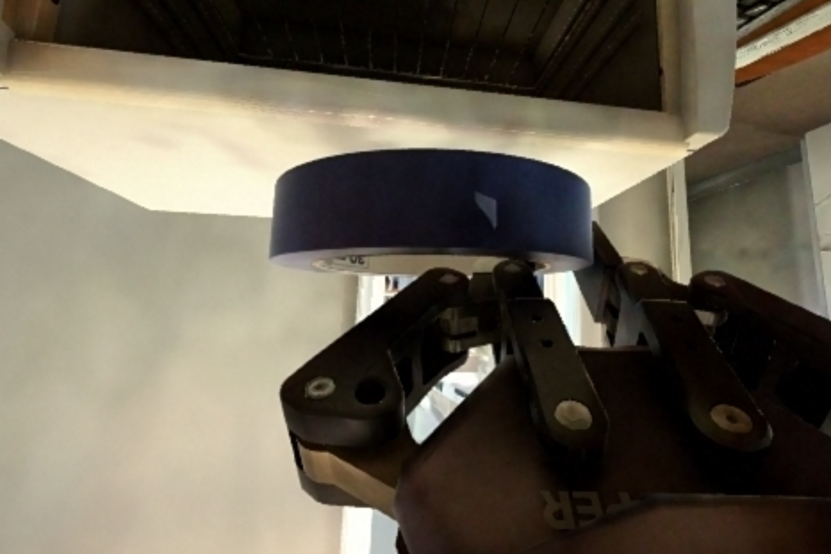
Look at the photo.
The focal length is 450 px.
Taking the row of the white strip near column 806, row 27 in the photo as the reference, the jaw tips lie below it.
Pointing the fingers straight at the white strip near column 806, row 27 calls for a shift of 28.7 centimetres right and 7.6 centimetres up.
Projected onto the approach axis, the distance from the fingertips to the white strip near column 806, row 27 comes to 31.4 centimetres.
